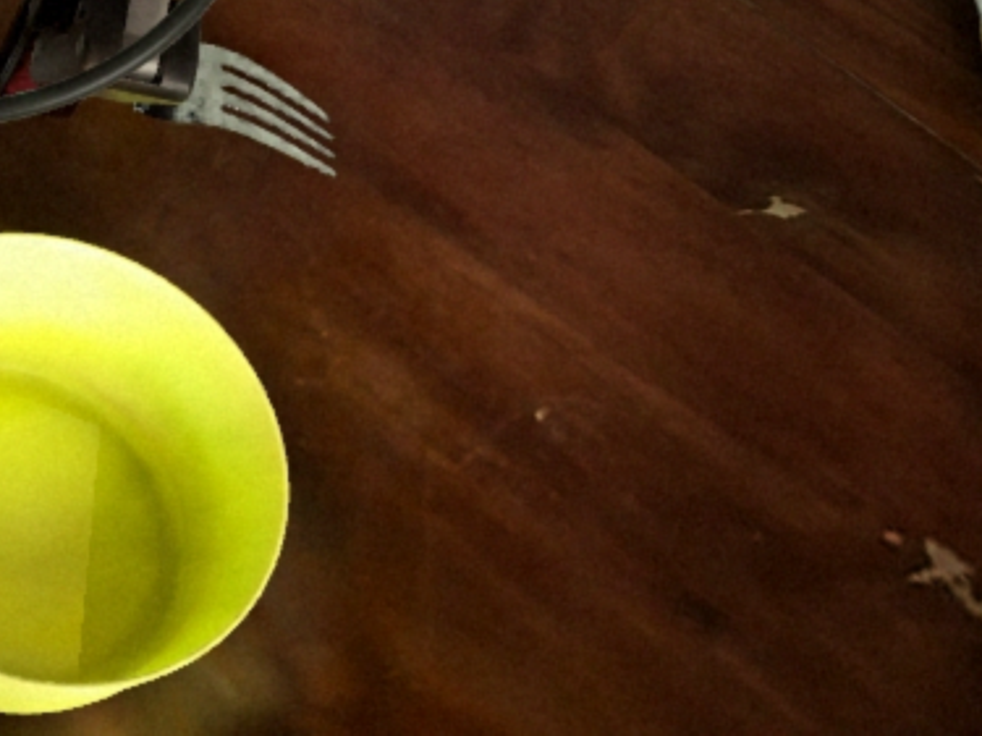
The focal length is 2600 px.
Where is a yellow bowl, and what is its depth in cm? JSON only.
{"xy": [48, 553], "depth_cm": 65.3}
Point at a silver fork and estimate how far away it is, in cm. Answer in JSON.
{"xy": [205, 111], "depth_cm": 69.1}
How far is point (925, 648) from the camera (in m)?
0.72
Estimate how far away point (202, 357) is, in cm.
65.7
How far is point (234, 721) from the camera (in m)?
0.65
